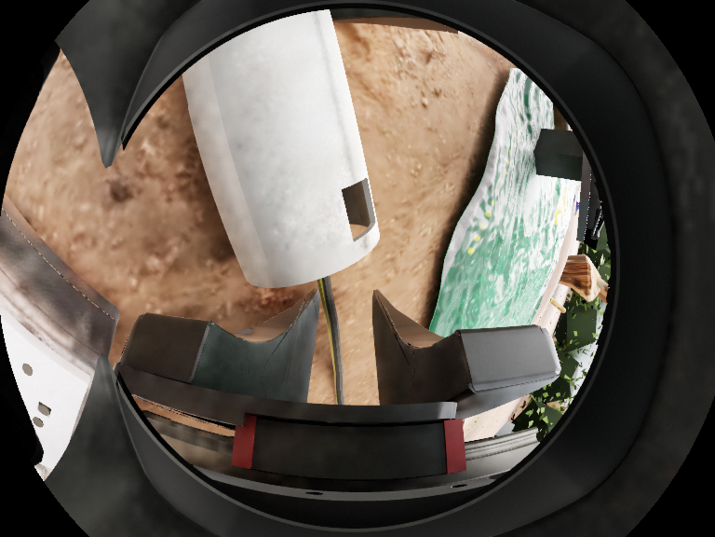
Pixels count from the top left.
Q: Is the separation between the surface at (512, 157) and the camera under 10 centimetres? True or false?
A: False
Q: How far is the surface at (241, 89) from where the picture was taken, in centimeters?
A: 5.5 centimetres
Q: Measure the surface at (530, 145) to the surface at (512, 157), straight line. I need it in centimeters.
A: 7.4 centimetres
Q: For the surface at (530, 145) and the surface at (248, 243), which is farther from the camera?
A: The surface at (530, 145)
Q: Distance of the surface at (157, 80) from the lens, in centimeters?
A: 0.9 centimetres
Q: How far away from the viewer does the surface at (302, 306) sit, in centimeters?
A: 11.3 centimetres
